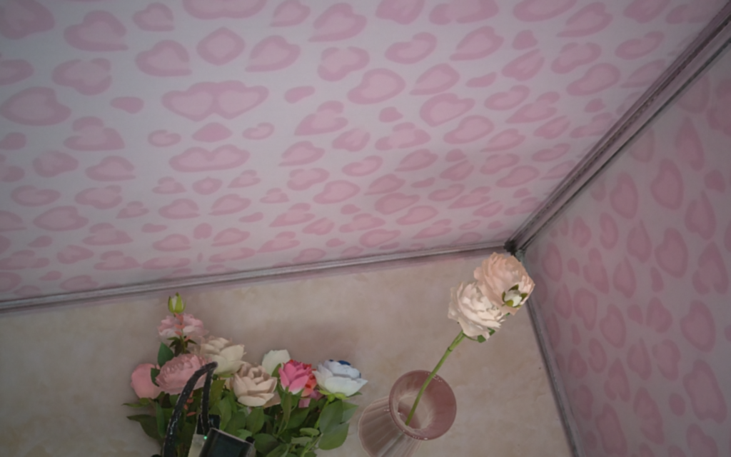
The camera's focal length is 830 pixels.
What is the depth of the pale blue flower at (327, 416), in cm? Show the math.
Actual size ≈ 13.4 cm
Edges: (318, 448), (343, 364)
Size in pixels = √((343 - 318)² + (448 - 364)²) = 88 px
Depth = focal length × actual size / size in pixels = 830 × 13.4 / 88 = 126.4 cm
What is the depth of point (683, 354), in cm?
119.7
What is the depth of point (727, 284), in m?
1.094
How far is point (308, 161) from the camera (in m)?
1.139
